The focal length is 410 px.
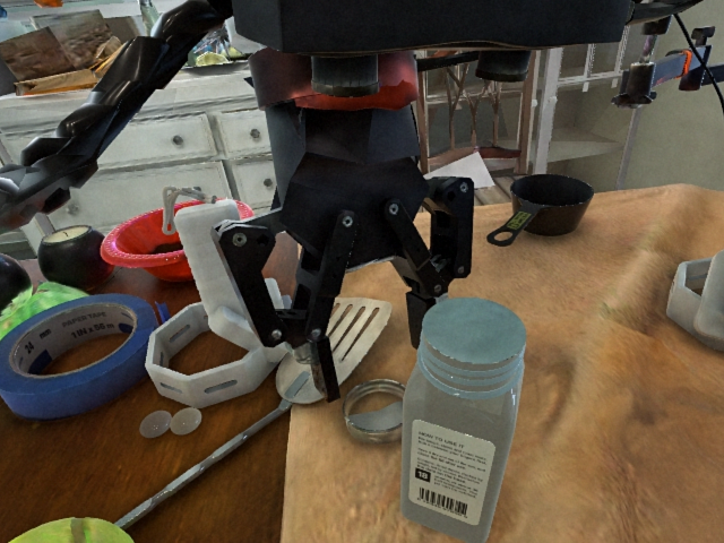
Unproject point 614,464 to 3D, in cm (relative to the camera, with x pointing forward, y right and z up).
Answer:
(20.1, 12.7, -9.7)

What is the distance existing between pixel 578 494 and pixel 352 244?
6.17 inches

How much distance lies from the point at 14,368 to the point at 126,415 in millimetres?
84

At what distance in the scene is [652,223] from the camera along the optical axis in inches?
15.88

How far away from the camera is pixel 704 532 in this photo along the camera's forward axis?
0.584ft

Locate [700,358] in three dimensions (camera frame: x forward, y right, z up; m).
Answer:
(0.261, 0.223, -0.057)

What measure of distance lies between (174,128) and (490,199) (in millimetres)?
1086

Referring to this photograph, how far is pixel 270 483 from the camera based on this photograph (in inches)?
9.07

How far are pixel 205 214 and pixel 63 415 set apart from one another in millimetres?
174

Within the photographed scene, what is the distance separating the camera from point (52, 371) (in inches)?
13.07

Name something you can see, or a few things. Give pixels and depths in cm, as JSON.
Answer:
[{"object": "jar", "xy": [442, 441], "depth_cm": 15.6}, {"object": "blue tape roll", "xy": [34, 398], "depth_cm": 27.4}, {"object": "light grey plastic gadget", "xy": [221, 317], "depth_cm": 26.9}, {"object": "candle holder", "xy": [66, 268], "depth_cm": 40.6}]

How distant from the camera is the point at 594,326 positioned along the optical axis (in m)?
0.289

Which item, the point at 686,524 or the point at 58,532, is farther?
the point at 686,524

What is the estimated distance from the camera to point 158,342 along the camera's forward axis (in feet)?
1.024

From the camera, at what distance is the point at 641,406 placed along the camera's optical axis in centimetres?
22.9

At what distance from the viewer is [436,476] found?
0.169 metres

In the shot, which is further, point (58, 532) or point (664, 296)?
point (664, 296)

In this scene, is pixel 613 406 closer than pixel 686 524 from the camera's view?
No
